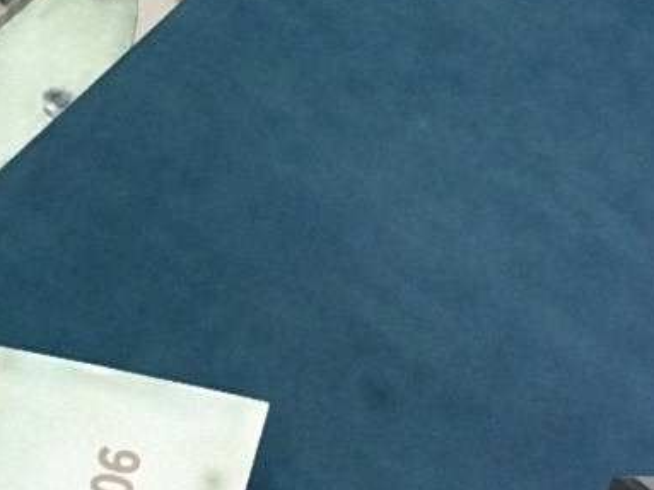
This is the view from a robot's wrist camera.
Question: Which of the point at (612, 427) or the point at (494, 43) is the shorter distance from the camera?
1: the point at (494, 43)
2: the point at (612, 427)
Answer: 2

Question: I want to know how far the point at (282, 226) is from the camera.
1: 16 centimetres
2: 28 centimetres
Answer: 2

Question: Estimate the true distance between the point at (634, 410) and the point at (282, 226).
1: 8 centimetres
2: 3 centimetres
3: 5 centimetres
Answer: 1

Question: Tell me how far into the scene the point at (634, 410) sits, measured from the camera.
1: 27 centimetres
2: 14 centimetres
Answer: 1

